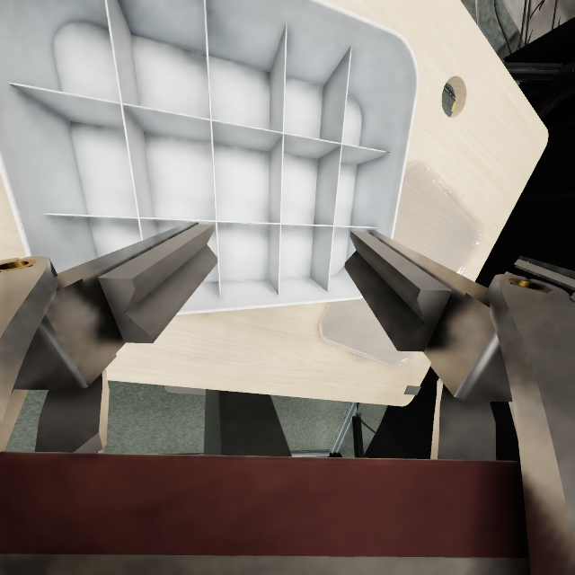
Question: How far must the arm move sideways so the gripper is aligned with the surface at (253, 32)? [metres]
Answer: Left: 0.025 m

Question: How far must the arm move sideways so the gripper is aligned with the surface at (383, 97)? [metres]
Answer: Right: 0.106 m

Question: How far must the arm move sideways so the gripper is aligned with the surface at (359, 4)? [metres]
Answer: Right: 0.084 m

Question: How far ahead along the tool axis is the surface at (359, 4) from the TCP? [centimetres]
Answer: 24.0 cm

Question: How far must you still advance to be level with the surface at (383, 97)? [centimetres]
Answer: 18.2 cm

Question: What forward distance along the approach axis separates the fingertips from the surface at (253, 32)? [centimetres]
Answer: 14.4 cm

